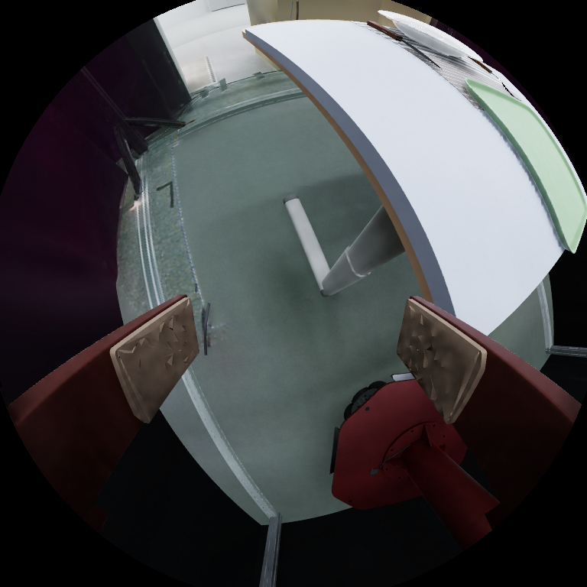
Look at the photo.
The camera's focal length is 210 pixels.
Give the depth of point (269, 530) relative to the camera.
~55.3 cm
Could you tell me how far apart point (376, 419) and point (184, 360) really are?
~62.9 cm
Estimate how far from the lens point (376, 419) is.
~51.1 cm
